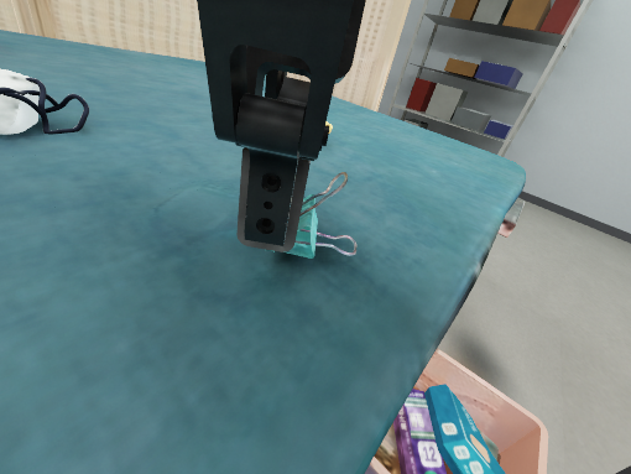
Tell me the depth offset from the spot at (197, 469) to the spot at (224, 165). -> about 13.4cm
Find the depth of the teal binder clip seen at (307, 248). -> about 12.5cm
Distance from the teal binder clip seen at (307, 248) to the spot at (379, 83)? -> about 64.2cm
